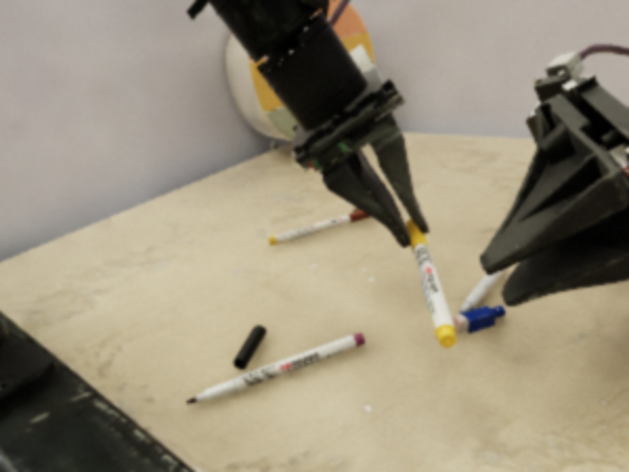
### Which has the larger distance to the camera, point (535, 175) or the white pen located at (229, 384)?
the white pen located at (229, 384)

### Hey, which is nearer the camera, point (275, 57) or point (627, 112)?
point (627, 112)

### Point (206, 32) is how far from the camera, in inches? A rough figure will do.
35 inches

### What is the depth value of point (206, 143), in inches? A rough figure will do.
36 inches

